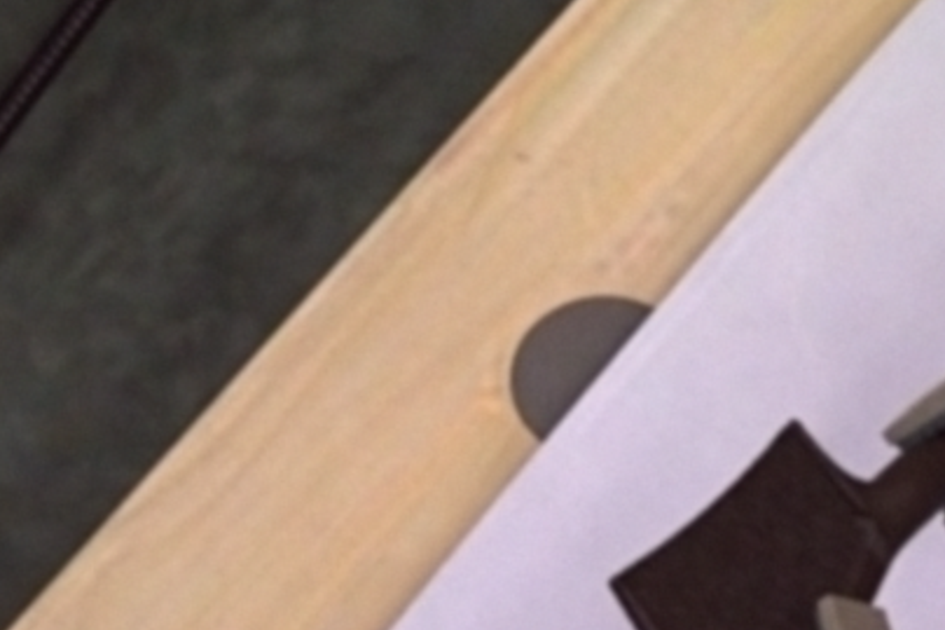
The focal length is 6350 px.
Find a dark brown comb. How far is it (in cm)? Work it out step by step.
Position in the image: (737, 553)
Edges: (784, 426), (897, 555)
Size in pixels = √((897 − 784)² + (555 − 426)²) = 171 px
Actual size ≈ 4.4 cm
Distance from the camera = focal length × actual size ÷ size in pixels = 6350 × 4.4 ÷ 171 = 163.4 cm
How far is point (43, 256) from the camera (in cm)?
266.8
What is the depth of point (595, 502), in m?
1.877
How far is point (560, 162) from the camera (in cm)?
196.3
